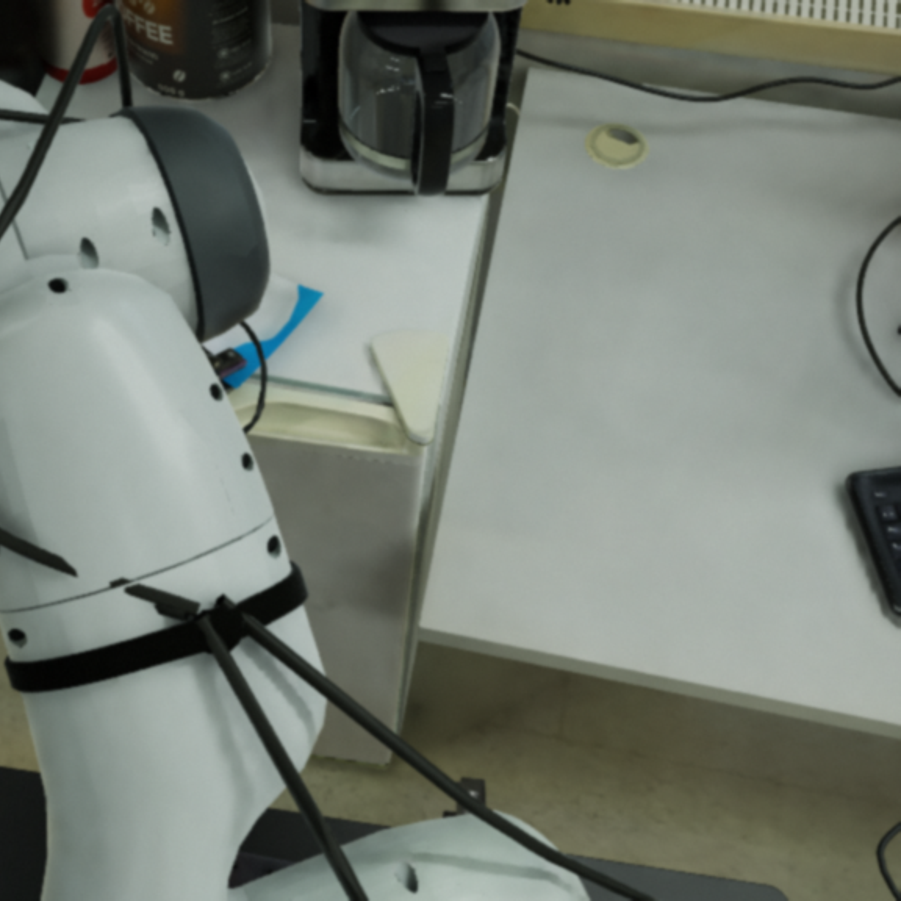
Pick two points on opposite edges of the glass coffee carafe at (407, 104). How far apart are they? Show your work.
Real size ≈ 14.3 cm
Edges: (337, 104), (492, 104)
Apparent size = 492 - 337 = 155 px
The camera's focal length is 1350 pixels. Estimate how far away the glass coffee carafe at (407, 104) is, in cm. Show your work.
Distance from the camera = focal length · real size / apparent size = 1350 · 14.3 / 155 = 124.5 cm
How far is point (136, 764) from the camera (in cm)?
46.0
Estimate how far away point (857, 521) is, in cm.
126.7
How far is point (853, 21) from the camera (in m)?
1.450
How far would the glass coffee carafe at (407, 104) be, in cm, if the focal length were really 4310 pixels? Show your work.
Distance from the camera = focal length · real size / apparent size = 4310 · 14.3 / 155 = 397.6 cm
